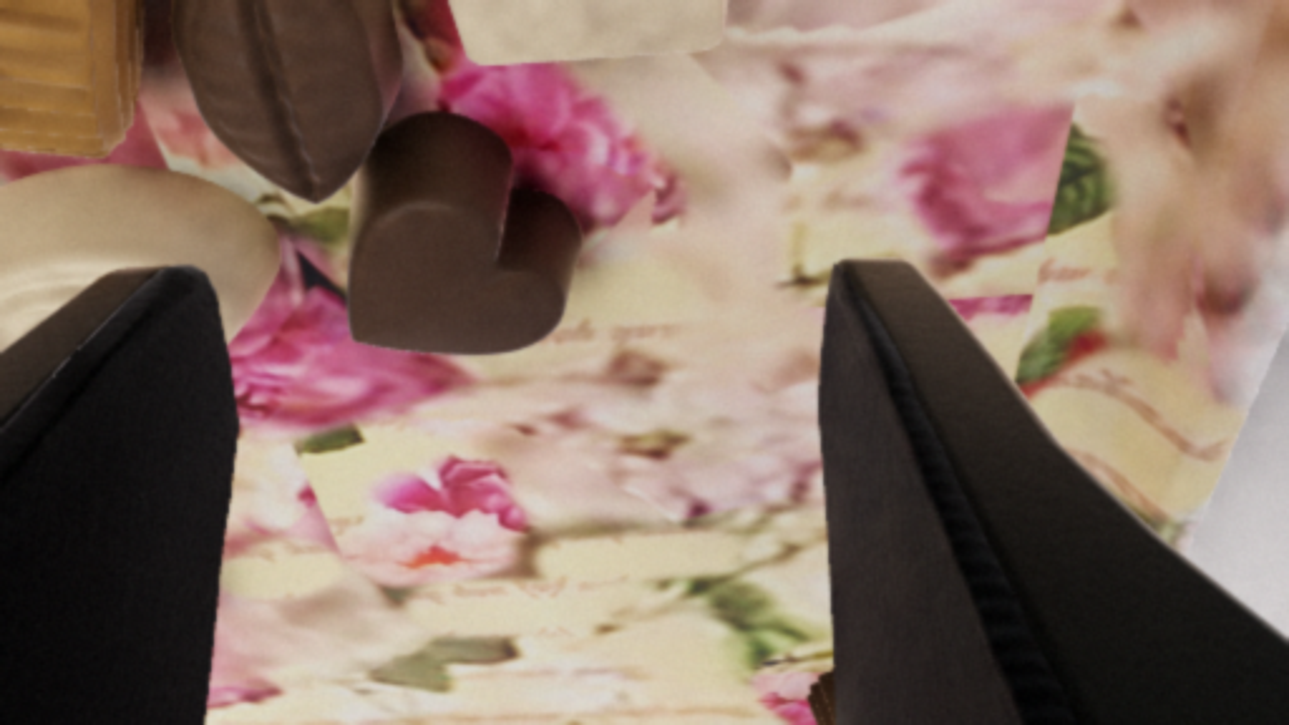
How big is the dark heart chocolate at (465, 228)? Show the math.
Real size ≈ 2.7 cm
Edges: (465, 115), (465, 354)
Size in the image = 354 - 115 = 239 px
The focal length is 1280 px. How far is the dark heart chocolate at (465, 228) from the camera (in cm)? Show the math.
Distance from the camera = focal length × real size / size in the image = 1280 × 2.7 / 239 = 14.5 cm
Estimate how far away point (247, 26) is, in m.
0.118
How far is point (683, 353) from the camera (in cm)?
16.7
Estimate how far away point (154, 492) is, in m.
0.071
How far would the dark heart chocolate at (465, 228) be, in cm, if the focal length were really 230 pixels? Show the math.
Distance from the camera = focal length × real size / size in the image = 230 × 2.7 / 239 = 2.6 cm
